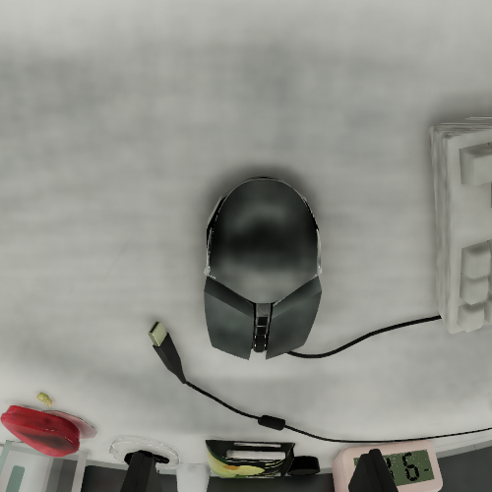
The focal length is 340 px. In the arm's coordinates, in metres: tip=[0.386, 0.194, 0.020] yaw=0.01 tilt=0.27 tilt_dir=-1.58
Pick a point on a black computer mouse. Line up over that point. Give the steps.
Black computer mouse: at (247, 233)
Where the gripper would land: (251, 296)
Gap right in the image ≈ -0.004 m
Gap up in the image ≈ 0.040 m
Image right, in the arm's axes = (cos(yaw), sin(yaw)) = (cos(0.01), sin(0.01)) = (1.000, 0.010)
Image up, in the arm's axes = (-sin(yaw), cos(yaw)) = (-0.010, 1.000)
Move = gap right × image right + gap up × image up = -0.004 × (1.000, 0.010) + 0.040 × (-0.010, 1.000) = (-0.004, 0.040) m
New position = tip + move = (0.386, 0.194) + (-0.004, 0.040) = (0.382, 0.234) m
Length of the move = √((-0.004)² + 0.040²) = 0.040 m
Lined up before the move (within 0.02 m)? 0.040 ≥ 0.02, so no
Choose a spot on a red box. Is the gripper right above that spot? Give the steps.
Red box: at (58, 428)
Where the gripper would land: (251, 296)
Gap right in the image ≈ -0.203 m
Gap up in the image ≈ -0.196 m
Image right, in the arm's axes = (cos(yaw), sin(yaw)) = (cos(0.01), sin(0.01)) = (1.000, 0.010)
Image up, in the arm's axes = (-sin(yaw), cos(yaw)) = (-0.010, 1.000)
Move = gap right × image right + gap up × image up = -0.203 × (1.000, 0.010) + (-0.196) × (-0.010, 1.000) = (-0.201, -0.198) m
New position = tip + move = (0.386, 0.194) + (-0.201, -0.198) = (0.185, -0.004) m
Length of the move = √((-0.201)² + (-0.198)²) = 0.282 m
Lined up (within 0.02 m)? 0.282 ≥ 0.02, so no
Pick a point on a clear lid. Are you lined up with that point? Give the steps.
Clear lid: at (167, 448)
Where the gripper would land: (251, 296)
Gap right in the image ≈ -0.092 m
Gap up in the image ≈ -0.256 m
Image right, in the arm's axes = (cos(yaw), sin(yaw)) = (cos(0.01), sin(0.01)) = (1.000, 0.010)
Image up, in the arm's axes = (-sin(yaw), cos(yaw)) = (-0.010, 1.000)
Move = gap right × image right + gap up × image up = -0.092 × (1.000, 0.010) + (-0.256) × (-0.010, 1.000) = (-0.089, -0.257) m
New position = tip + move = (0.386, 0.194) + (-0.089, -0.257) = (0.297, -0.063) m
Length of the move = √((-0.089)² + (-0.257)²) = 0.272 m
Lined up (within 0.02 m)? 0.272 ≥ 0.02, so no
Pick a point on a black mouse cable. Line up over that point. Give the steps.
Black mouse cable: at (158, 340)
Where the gripper would land: (251, 296)
Gap right in the image ≈ -0.062 m
Gap up in the image ≈ -0.050 m
Image right, in the arm's axes = (cos(yaw), sin(yaw)) = (cos(0.01), sin(0.01)) = (1.000, 0.010)
Image up, in the arm's axes = (-sin(yaw), cos(yaw)) = (-0.010, 1.000)
Move = gap right × image right + gap up × image up = -0.062 × (1.000, 0.010) + (-0.050) × (-0.010, 1.000) = (-0.061, -0.051) m
New position = tip + move = (0.386, 0.194) + (-0.061, -0.051) = (0.325, 0.143) m
Length of the move = √((-0.061)² + (-0.051)²) = 0.080 m
Lined up before the move (within 0.02 m)? 0.080 ≥ 0.02, so no
